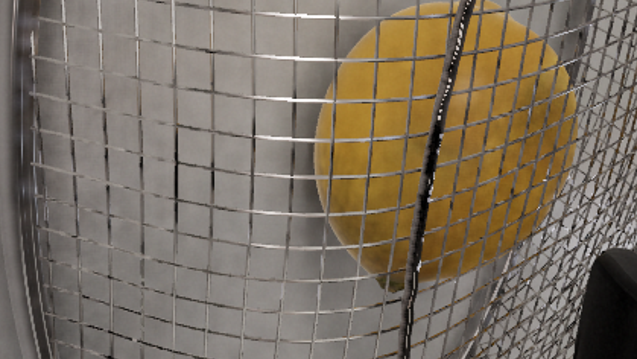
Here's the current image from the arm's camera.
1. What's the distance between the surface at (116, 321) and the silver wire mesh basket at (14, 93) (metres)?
0.066 metres
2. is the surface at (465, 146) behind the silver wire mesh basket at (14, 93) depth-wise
Yes
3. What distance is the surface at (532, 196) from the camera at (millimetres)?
195 millimetres
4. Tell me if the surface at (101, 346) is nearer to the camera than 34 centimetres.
Yes
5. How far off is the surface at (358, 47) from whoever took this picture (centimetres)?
20.7 centimetres
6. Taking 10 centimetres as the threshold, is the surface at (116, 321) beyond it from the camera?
Yes
